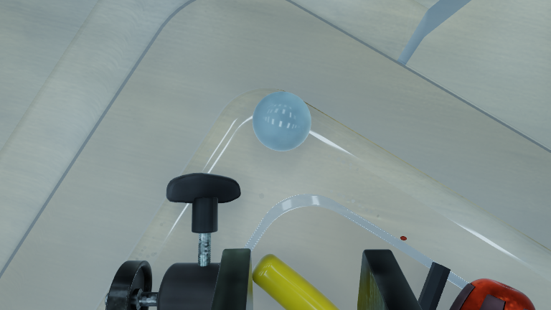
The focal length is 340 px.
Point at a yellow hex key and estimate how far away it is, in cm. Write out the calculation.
Pixel: (291, 293)
Endpoints: (281, 306), (304, 278)
Span in the image = sqrt((304 - 281)^2 + (306 - 278)^2) = 36 px
Actual span ≈ 1.4 cm
Depth = focal length * actual span / span in the image = 340 * 1.4 / 36 = 13.2 cm
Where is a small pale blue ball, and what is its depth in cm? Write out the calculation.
Pixel: (277, 115)
Endpoints: (281, 91), (281, 151)
Span in the image = 151 - 91 = 60 px
Actual span ≈ 2.4 cm
Depth = focal length * actual span / span in the image = 340 * 2.4 / 60 = 13.6 cm
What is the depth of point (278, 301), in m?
0.140
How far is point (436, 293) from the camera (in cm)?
14.0
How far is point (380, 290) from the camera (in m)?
0.076
